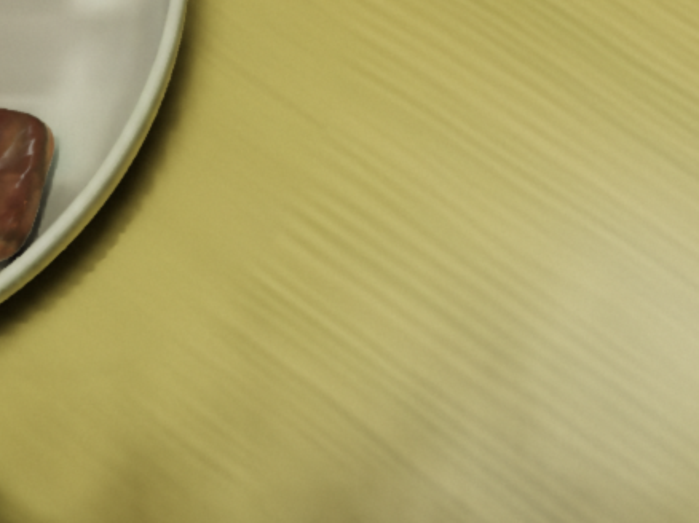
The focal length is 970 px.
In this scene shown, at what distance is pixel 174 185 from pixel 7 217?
43mm

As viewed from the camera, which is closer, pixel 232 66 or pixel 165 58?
pixel 165 58

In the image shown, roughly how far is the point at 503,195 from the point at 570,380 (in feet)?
0.16

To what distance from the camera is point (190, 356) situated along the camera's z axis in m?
0.24

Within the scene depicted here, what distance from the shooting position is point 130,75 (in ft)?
0.83

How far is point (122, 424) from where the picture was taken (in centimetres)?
23.6

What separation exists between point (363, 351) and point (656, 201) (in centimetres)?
8.3

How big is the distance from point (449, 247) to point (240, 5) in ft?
0.29

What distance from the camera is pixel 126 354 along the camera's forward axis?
241 millimetres

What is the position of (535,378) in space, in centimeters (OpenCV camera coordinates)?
(4.5, 2.8, 23.2)

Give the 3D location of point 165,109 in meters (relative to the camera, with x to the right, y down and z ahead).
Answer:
(-0.049, -0.040, 0.259)

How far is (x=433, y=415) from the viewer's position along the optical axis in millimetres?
231

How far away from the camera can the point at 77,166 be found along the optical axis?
25.0 centimetres

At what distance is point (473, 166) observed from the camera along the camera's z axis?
0.25 meters

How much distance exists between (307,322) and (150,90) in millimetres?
66

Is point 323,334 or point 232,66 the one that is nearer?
point 323,334

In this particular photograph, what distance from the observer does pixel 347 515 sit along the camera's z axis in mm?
226

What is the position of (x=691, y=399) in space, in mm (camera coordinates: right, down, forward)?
(82, 33, 228)

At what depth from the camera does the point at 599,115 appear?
0.820 ft

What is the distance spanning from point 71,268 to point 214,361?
0.147 ft

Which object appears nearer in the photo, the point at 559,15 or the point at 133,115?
the point at 133,115
